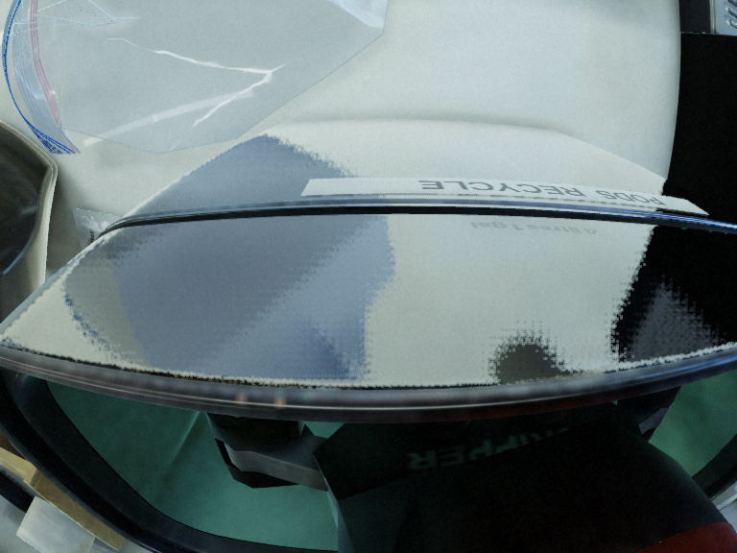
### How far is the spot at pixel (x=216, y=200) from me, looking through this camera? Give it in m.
0.075 metres

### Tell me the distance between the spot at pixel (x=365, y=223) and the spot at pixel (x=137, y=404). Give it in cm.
9.2 centimetres

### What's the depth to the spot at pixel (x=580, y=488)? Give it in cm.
3.4 centimetres

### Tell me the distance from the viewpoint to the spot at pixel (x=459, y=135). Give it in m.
0.146 metres

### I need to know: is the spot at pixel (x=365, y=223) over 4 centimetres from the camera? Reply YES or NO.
YES

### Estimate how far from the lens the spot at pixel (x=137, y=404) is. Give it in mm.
90 millimetres

